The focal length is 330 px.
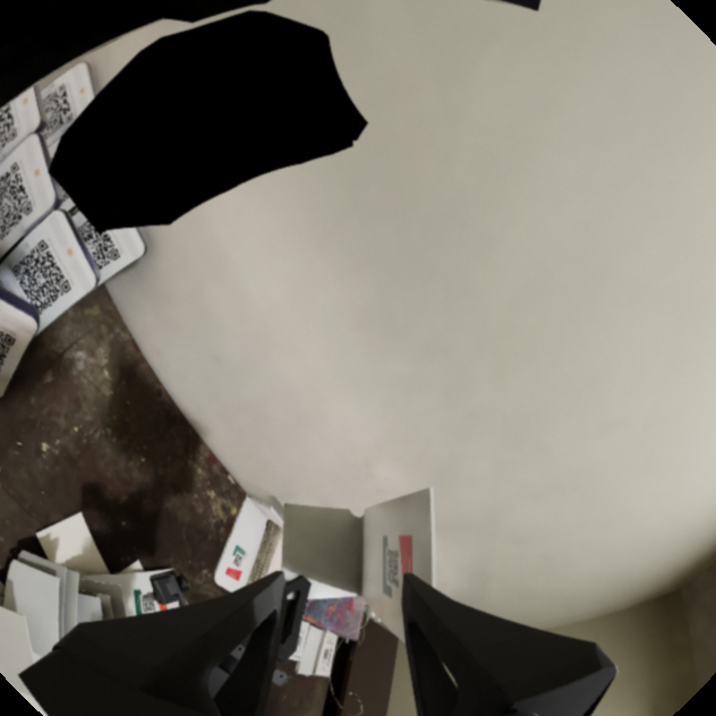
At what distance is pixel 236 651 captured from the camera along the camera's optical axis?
16.9 cm

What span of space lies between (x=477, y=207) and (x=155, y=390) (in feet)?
1.727

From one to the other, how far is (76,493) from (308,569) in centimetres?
32.3

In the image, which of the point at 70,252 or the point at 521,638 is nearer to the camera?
the point at 521,638

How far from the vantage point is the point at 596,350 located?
33.3 centimetres

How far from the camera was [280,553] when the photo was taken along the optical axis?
63.1 cm

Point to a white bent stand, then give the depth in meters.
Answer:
(402, 523), 0.190 meters

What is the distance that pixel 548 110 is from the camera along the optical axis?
20.4cm

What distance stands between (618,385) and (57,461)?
752 mm

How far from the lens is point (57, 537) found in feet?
0.781

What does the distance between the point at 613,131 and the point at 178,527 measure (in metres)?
0.790

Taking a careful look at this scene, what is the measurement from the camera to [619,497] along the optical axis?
492 millimetres

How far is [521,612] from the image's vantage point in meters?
1.050

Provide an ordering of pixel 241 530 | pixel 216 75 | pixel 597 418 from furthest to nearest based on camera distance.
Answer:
pixel 241 530, pixel 597 418, pixel 216 75

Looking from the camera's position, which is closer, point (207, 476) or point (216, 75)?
point (216, 75)

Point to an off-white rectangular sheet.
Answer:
(82, 552)

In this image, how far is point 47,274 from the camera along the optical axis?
233 millimetres

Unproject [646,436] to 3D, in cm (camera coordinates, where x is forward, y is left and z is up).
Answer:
(39.3, -48.9, -13.3)

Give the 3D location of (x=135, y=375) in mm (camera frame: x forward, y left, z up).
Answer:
(434, 350, -27)
